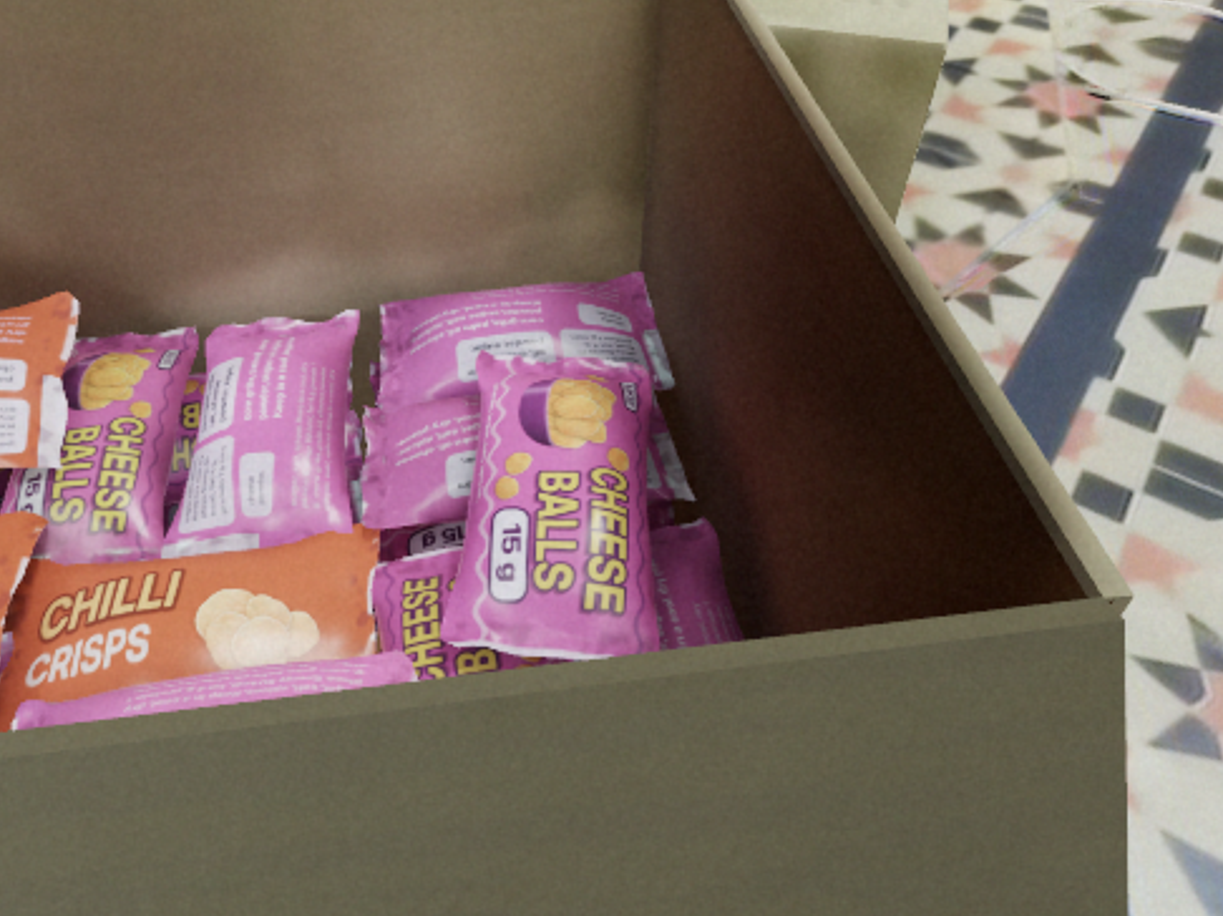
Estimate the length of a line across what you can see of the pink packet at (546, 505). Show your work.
Physical size ≈ 6.4 cm
Edges: (468, 500), (646, 512)
Size in the image = √((646 - 468)² + (512 - 500)²) = 178 px
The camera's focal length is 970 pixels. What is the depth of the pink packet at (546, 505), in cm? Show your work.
Depth = focal length × physical size / size in the image = 970 × 6.4 / 178 = 34.9 cm
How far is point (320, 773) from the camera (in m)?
0.14
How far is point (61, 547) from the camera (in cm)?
38.5
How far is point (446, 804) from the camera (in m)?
0.14
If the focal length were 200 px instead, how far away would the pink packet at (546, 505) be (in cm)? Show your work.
Depth = focal length × physical size / size in the image = 200 × 6.4 / 178 = 7.2 cm
